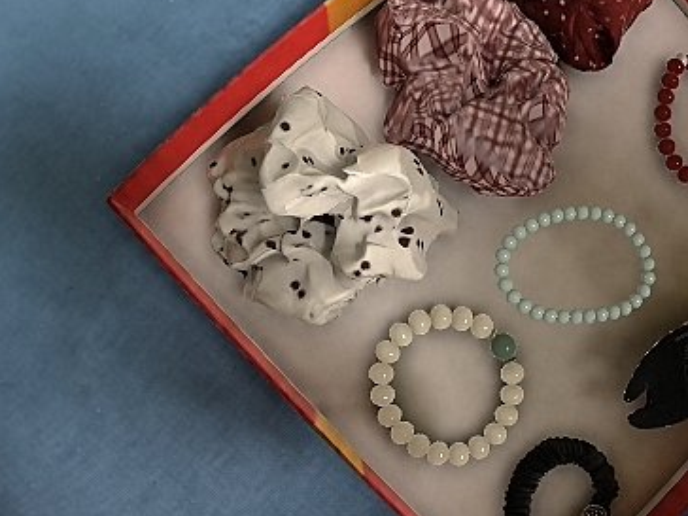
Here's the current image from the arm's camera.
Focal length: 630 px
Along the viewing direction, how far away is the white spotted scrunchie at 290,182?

20.0 centimetres

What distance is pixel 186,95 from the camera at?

26.7 centimetres

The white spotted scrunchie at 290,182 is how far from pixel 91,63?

13.5 centimetres

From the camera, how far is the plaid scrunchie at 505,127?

23.3 centimetres

